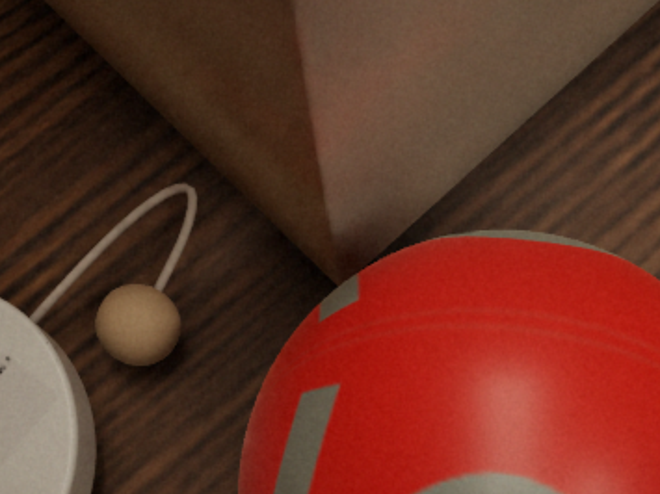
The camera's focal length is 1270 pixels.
<question>For the point at (413, 78) and the point at (132, 381), which is farther from the camera?</question>
<answer>The point at (132, 381) is the more distant one.</answer>
<question>What's the 3D distance the point at (575, 28) to the point at (274, 335) (centimetres)?</question>
<answer>Somewhere around 6.0 cm.</answer>
<question>The point at (274, 335) is how far from the camera (centimetres)?</question>
<answer>The depth is 18.2 cm.</answer>
<question>Work out how far the point at (335, 416) is from the camera's viewpoint. [centimetres]</question>
<answer>It's roughly 12.2 cm from the lens.</answer>
<question>Need depth of the point at (620, 277) from the camera. [centimetres]</question>
<answer>Depth: 13.0 cm.</answer>
